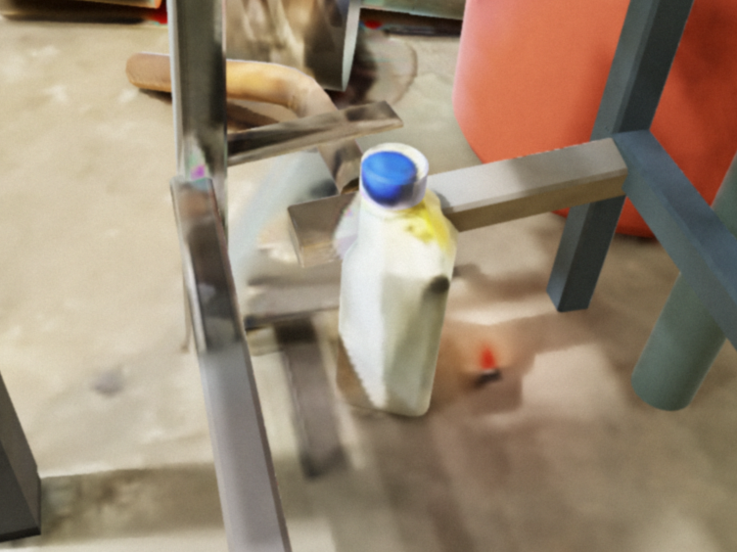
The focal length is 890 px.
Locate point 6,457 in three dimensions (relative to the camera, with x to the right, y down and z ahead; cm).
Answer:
(-18.8, 9.5, 47.2)

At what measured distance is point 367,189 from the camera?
0.50 metres

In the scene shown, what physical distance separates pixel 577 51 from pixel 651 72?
0.12m

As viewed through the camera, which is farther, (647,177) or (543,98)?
(543,98)

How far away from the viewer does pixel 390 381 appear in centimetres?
57.9

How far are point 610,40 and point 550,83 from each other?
0.06m

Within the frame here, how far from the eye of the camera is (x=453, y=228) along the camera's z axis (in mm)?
546

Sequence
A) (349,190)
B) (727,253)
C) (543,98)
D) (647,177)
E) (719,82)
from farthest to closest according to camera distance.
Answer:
(349,190) → (543,98) → (719,82) → (647,177) → (727,253)

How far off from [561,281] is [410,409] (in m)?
0.17

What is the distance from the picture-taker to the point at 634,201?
556 millimetres

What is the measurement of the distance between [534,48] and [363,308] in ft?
0.91

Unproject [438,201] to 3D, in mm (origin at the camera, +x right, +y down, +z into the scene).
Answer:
(43, -45, 535)

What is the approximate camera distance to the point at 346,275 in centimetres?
52.2

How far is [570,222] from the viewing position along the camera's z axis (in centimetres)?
64.6

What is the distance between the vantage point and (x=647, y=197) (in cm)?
54.0

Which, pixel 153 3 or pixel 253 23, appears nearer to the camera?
pixel 253 23

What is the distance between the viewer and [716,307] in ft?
1.59

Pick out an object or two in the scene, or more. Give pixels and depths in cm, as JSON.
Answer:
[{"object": "white bottle", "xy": [397, 312], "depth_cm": 53.3}]
